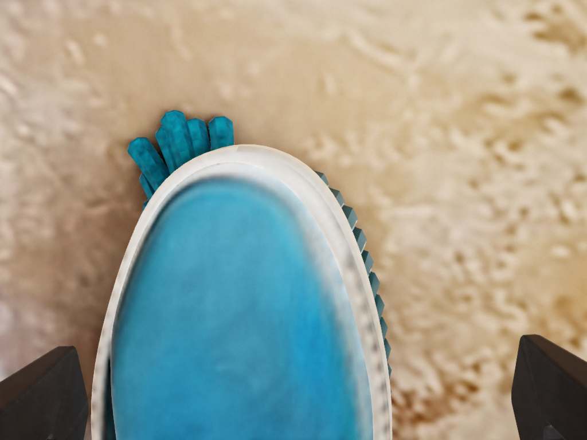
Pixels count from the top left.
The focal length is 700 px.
1. Next: pixel (x=568, y=152) or the blue oval scrubbing brush at (x=236, y=232), which is closer to the camera?
Options: the blue oval scrubbing brush at (x=236, y=232) | pixel (x=568, y=152)
the blue oval scrubbing brush at (x=236, y=232)
2. Give me the range from the camera to pixel (x=102, y=275).
Options: 9.8 centimetres | 5.1 centimetres | 18.8 centimetres
18.8 centimetres
3. Give me the depth of pixel (x=130, y=297).
Options: 14.0 centimetres | 10.0 centimetres
14.0 centimetres
4. So how far is pixel (x=304, y=169) from the blue oval scrubbing brush at (x=236, y=232)?
Options: 2.9 centimetres | 4.6 centimetres | 1.8 centimetres
1.8 centimetres
5. Compare pixel (x=386, y=205) with pixel (x=304, y=169): which one is closer to the camera?
Options: pixel (x=386, y=205) | pixel (x=304, y=169)
pixel (x=304, y=169)
6. How far away does pixel (x=79, y=279) sit from the point where this was shot?
Options: 18.7 centimetres | 11.1 centimetres
18.7 centimetres
